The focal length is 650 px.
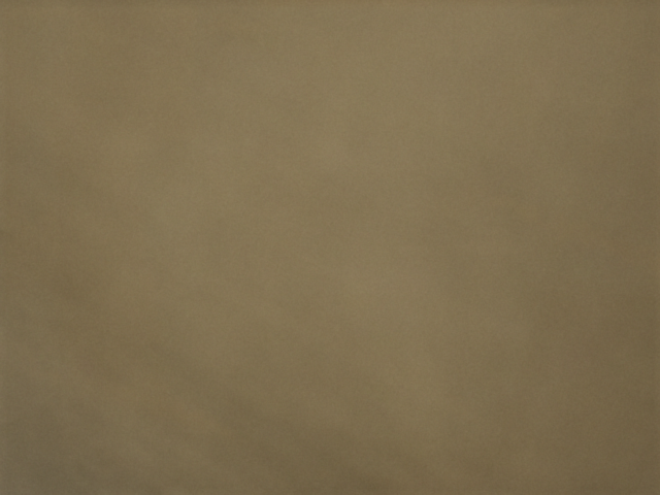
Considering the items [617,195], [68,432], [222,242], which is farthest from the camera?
[68,432]

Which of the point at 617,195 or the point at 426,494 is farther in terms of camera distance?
the point at 426,494

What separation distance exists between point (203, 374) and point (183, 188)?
0.03m

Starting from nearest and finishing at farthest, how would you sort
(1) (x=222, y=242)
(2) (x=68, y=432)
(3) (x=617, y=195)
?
(3) (x=617, y=195)
(1) (x=222, y=242)
(2) (x=68, y=432)

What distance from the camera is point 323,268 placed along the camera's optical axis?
0.07 meters

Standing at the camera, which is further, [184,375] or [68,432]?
[68,432]

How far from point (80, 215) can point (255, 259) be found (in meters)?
0.02

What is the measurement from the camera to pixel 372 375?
75 millimetres

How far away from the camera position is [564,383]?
0.212 ft

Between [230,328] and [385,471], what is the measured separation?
27 millimetres

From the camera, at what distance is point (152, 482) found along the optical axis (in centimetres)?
10.9

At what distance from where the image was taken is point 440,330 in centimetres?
6.7

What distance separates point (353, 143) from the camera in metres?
0.06

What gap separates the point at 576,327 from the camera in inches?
2.39

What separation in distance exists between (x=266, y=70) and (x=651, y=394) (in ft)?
0.15

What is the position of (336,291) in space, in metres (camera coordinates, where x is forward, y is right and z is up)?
(0.070, 0.001, -0.005)

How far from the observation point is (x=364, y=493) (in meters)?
0.09

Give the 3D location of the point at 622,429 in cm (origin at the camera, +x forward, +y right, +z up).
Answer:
(6.5, 2.9, -1.8)

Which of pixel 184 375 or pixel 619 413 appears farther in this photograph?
pixel 184 375

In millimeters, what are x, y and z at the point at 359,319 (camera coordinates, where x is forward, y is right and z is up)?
(71, 3, -8)

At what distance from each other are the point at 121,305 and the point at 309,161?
39mm

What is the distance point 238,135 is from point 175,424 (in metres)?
0.05

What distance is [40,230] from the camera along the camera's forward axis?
0.09 metres
